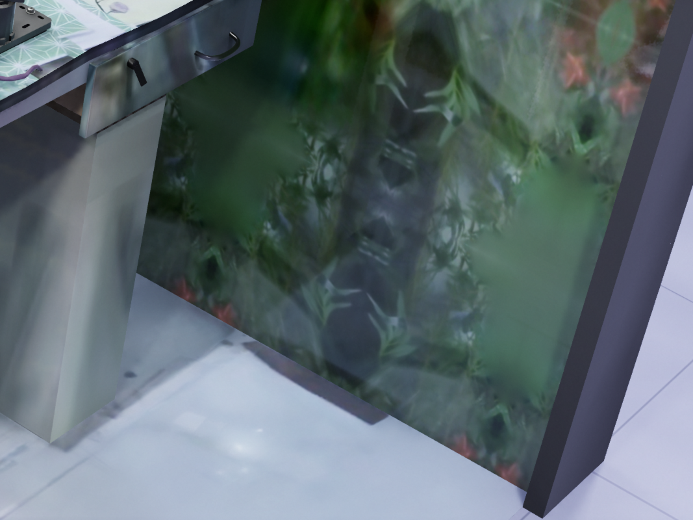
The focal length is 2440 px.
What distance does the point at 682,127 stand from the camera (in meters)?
3.72

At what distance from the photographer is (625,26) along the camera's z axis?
3686 mm

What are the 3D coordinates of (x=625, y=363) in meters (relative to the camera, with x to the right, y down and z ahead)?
(0.465, 0.172, 4.069)

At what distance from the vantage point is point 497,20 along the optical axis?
3.81 meters

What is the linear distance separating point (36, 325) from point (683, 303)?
4.539 ft

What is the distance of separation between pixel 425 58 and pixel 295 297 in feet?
1.83

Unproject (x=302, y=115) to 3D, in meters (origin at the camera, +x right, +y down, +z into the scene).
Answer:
(-0.074, -0.242, 4.090)

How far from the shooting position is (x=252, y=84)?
4.12 meters

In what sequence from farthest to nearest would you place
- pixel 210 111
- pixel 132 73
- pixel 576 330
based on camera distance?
pixel 210 111 > pixel 576 330 > pixel 132 73

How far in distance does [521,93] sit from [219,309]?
807mm

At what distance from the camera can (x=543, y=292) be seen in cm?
395.9

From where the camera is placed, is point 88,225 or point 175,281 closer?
point 88,225

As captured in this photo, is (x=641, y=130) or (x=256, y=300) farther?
(x=256, y=300)

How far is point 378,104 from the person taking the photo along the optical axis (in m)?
3.99

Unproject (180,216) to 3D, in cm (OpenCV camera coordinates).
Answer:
(-29.3, -7.6, 432.6)

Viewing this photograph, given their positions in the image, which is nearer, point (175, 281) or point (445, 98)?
point (445, 98)

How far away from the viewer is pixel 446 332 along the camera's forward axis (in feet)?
13.45

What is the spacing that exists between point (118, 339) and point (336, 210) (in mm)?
428

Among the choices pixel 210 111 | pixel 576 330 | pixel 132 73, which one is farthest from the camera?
pixel 210 111

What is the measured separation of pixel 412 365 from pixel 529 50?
650 millimetres

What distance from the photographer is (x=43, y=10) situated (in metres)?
3.53

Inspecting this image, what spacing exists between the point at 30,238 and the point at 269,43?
0.54m

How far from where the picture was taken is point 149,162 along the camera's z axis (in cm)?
384.4
